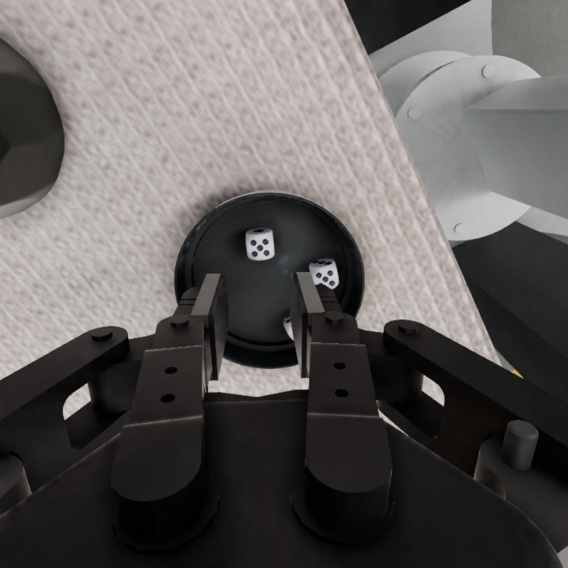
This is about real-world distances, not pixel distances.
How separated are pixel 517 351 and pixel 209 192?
22.63 inches

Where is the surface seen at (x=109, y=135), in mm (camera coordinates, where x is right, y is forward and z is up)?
(-71, 175, 61)

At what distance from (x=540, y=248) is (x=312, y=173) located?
1.977ft

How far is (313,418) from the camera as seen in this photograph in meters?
0.07

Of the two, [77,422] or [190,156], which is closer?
[77,422]

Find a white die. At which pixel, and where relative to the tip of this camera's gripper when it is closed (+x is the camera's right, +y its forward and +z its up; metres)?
(254, 239), offset (-0.003, 0.024, 0.026)

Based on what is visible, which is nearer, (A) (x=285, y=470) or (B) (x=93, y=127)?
(A) (x=285, y=470)

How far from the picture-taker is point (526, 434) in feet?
0.24

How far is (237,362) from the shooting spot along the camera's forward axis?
195 millimetres

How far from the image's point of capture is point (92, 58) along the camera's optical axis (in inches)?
6.46

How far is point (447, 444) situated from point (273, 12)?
0.520 ft

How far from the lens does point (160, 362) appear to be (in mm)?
87

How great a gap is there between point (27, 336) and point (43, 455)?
142 mm

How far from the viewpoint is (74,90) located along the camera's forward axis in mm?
168

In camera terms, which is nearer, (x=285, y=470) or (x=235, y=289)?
(x=285, y=470)

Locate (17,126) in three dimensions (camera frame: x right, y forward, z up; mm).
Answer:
(-90, 144, 53)

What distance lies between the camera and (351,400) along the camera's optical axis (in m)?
0.07

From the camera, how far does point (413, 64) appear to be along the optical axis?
0.66m
